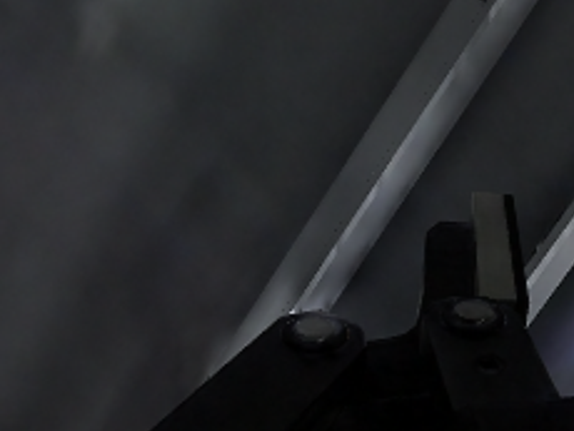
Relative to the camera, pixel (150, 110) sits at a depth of 0.287m.
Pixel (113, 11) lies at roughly 0.302m from the camera.
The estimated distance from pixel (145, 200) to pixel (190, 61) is 0.041m.
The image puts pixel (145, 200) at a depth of 0.284m.
